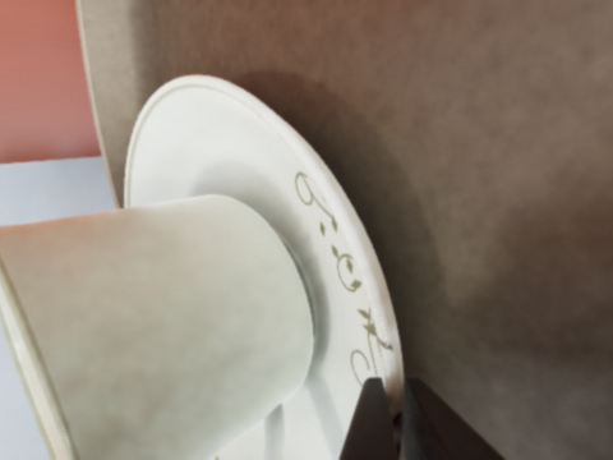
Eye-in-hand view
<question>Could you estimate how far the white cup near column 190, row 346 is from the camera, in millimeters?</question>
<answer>approx. 76 millimeters</answer>
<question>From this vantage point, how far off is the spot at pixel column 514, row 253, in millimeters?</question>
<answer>approx. 67 millimeters</answer>
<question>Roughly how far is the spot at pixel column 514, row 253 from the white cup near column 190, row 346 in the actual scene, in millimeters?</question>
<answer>approx. 65 millimeters</answer>
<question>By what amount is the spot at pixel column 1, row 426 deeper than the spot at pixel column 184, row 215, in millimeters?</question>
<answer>approx. 199 millimeters</answer>
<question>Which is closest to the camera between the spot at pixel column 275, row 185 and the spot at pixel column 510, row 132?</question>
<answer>the spot at pixel column 510, row 132</answer>
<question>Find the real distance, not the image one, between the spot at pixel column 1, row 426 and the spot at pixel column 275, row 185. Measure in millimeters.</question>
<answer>approx. 320 millimeters</answer>
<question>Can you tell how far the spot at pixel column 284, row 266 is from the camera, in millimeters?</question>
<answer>approx. 95 millimeters</answer>
